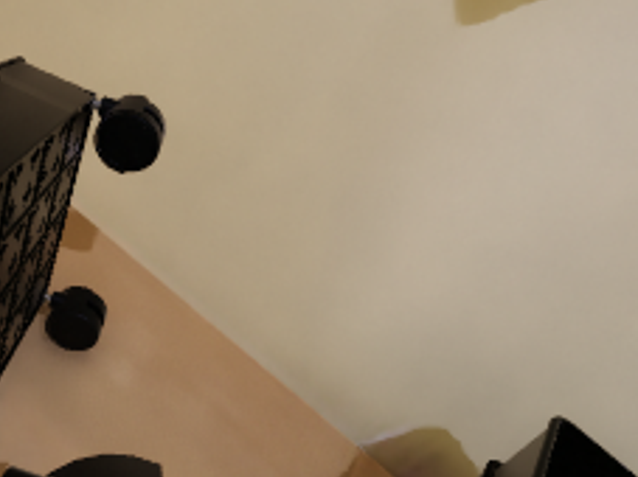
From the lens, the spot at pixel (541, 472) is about 13.7 inches away.
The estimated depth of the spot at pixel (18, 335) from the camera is 13.1 inches.
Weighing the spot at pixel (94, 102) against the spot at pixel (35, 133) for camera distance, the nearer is the spot at pixel (35, 133).
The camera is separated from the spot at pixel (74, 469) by 3.7 inches.
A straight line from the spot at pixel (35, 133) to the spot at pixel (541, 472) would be 12.9 inches long.
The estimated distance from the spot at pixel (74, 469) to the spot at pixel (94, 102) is 11.2 inches.
